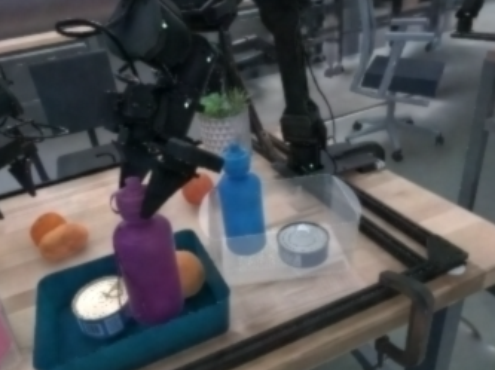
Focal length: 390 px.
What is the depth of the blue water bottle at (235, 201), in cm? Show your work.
True size ≈ 7.0 cm
Edge pixels: (220, 204), (263, 197)
Apparent size = √((263 - 220)² + (204 - 197)²) = 44 px
Distance = focal length · true size / apparent size = 390 · 7.0 / 44 = 62.0 cm
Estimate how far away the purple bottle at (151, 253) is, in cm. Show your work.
True size ≈ 7.1 cm
Edge pixels: (116, 260), (175, 250)
Apparent size = √((175 - 116)² + (260 - 250)²) = 60 px
Distance = focal length · true size / apparent size = 390 · 7.1 / 60 = 46.1 cm
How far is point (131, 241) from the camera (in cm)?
44.4
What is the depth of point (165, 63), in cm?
39.0
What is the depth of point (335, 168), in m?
0.833
